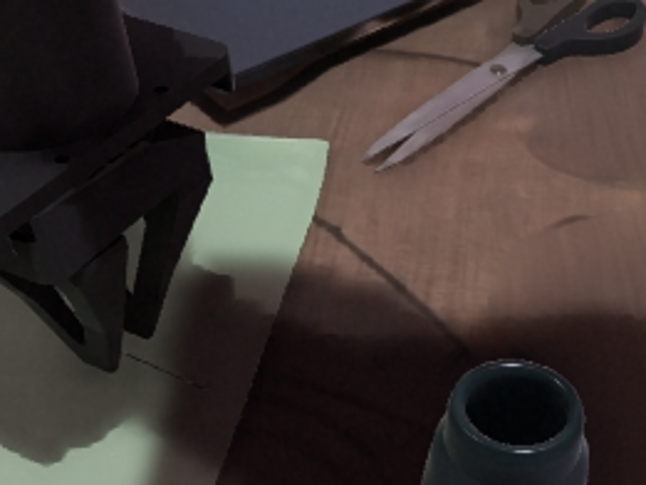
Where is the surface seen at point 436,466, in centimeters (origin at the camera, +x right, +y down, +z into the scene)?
(2.5, 4.9, 20.0)

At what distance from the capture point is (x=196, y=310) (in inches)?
14.73

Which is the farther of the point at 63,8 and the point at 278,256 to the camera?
the point at 278,256

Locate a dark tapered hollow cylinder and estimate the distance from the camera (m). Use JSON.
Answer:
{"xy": [513, 463], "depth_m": 0.183}

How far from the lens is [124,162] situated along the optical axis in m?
0.279

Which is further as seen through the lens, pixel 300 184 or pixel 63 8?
pixel 300 184

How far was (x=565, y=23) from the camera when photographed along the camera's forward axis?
1.683 ft

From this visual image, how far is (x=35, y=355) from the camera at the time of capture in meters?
0.360

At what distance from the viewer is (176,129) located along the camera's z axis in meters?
0.302

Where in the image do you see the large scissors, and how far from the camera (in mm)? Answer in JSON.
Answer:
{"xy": [553, 43], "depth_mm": 500}

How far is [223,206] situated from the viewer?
425mm

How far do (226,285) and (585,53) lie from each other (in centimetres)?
25.0

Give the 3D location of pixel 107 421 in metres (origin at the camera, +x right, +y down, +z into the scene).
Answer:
(-0.073, 0.063, 0.332)

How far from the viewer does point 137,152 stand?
283mm

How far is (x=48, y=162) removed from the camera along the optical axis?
260mm

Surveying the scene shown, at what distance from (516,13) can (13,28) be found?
35.4cm

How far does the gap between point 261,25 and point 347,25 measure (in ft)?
0.143

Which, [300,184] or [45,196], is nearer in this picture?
[45,196]

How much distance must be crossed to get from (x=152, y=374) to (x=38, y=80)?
0.129 metres
